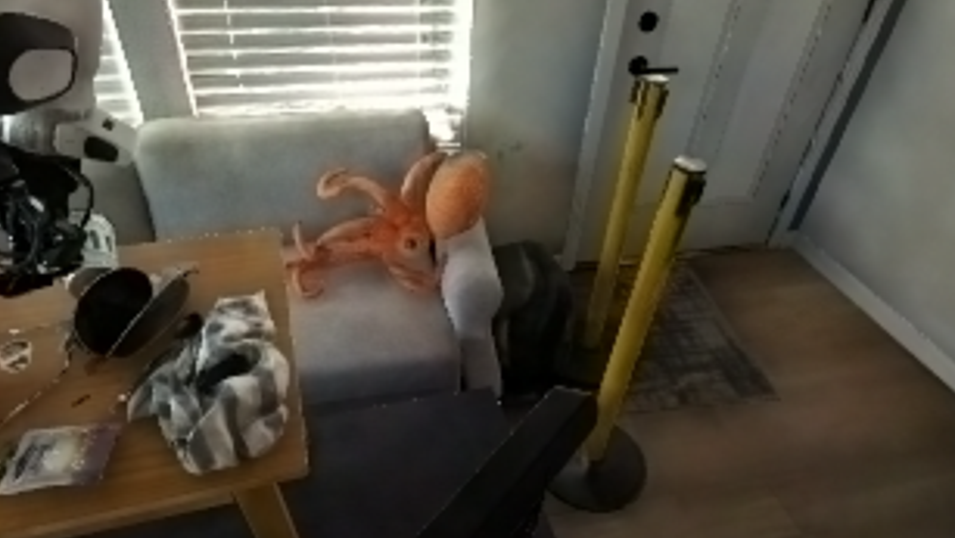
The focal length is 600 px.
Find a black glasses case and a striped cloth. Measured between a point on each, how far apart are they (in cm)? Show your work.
Black glasses case: pixel (110, 315), depth ~ 83.3 cm
Striped cloth: pixel (256, 399), depth ~ 67.2 cm
Gap across the image ~ 27.1 cm
Depth gap = 83.3 - 67.2 = 16.1 cm
Total distance = sqrt(gap across the image**2 + depth gap**2) = sqrt(27.1**2 + 16.1**2) = 31.5 cm
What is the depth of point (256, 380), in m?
0.674
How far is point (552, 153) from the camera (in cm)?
216.3
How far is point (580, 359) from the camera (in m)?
2.064
